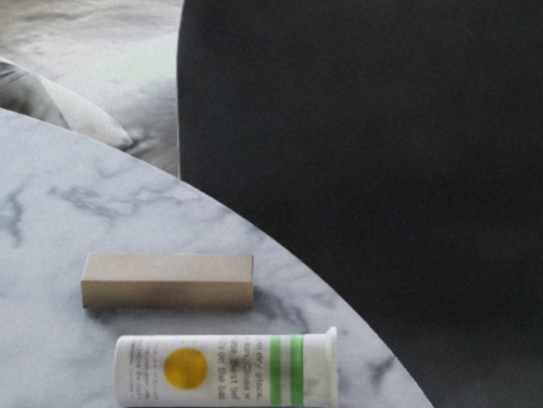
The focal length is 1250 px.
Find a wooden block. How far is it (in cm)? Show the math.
Location: (234, 285)
Opposite edges: (81, 281), (253, 281)
Size in pixels = 253 - 81 = 172 px
Real size ~ 7.6 cm
Depth = focal length * real size / size in pixels = 1250 * 7.6 / 172 = 55.2 cm
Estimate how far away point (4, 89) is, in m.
1.321
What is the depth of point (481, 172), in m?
1.135
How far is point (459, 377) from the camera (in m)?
1.043
